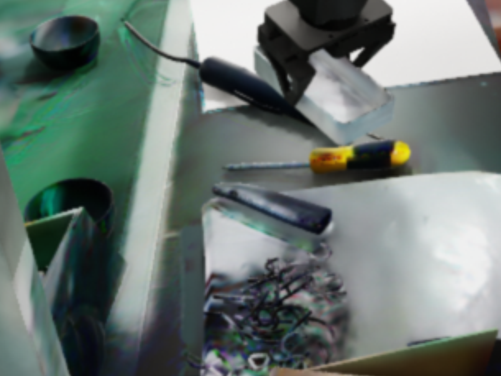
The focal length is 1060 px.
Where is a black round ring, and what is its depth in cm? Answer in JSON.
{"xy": [82, 28], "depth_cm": 136.2}
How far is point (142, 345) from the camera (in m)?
0.907
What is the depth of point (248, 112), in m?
1.179
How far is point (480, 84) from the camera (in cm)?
117.2
